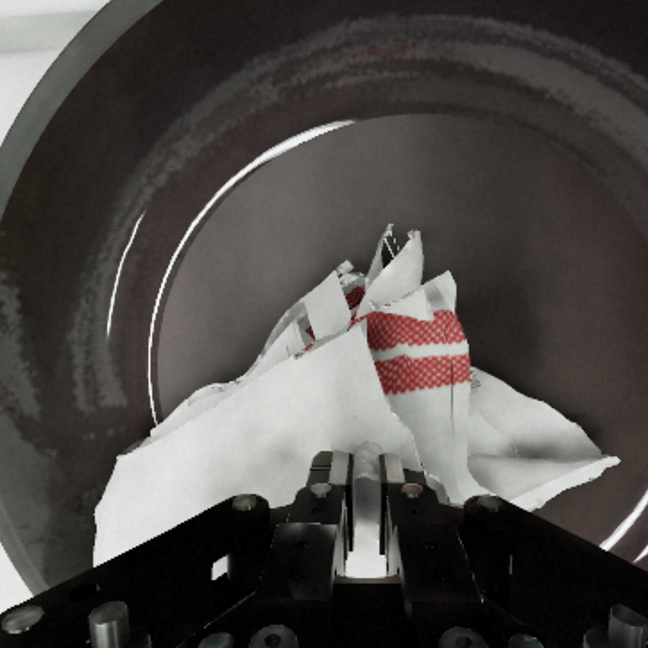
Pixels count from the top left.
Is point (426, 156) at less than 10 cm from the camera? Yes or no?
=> No
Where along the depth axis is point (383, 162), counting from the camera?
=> Approx. 19.8 cm
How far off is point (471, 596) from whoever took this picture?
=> Approx. 7.6 cm
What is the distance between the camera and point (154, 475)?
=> Approx. 18.4 cm
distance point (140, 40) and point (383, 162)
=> Approx. 8.8 cm
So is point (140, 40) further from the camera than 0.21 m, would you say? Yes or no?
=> No
